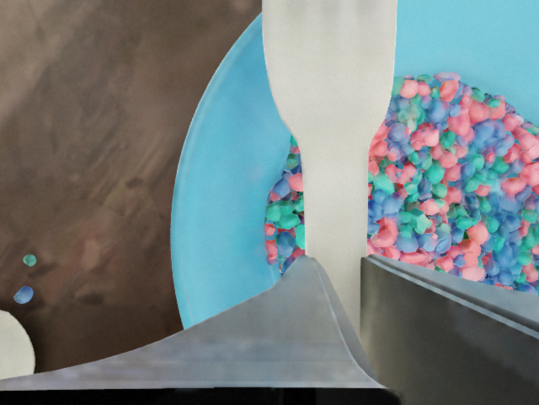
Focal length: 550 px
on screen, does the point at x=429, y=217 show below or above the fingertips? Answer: Above.
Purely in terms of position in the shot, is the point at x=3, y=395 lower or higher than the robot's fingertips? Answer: Lower.
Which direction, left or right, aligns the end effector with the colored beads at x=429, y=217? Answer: Right.
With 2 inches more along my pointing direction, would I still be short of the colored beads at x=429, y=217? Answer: Yes.
